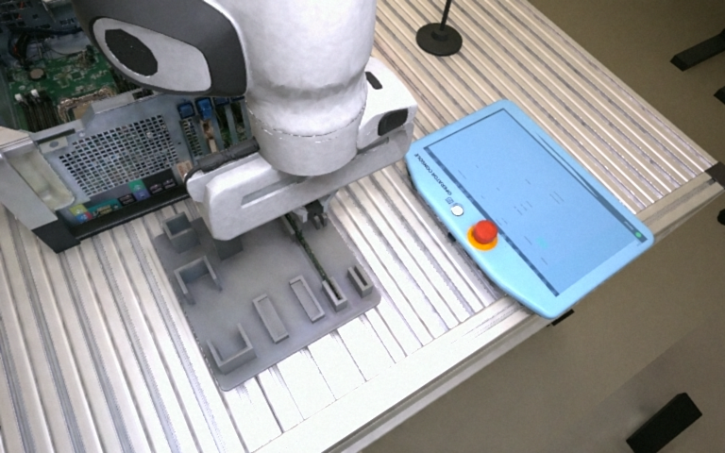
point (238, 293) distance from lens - 0.56 m
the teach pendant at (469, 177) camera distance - 0.63 m
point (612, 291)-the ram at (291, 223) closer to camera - The ram at (291, 223)
